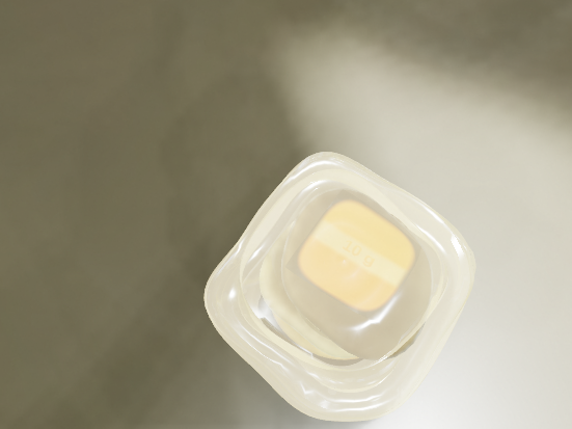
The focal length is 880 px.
- Is the clear plastic container's width under 79 mm? Answer yes or no.
- Yes
- What distance is the clear plastic container from the camera at?
- 141 mm
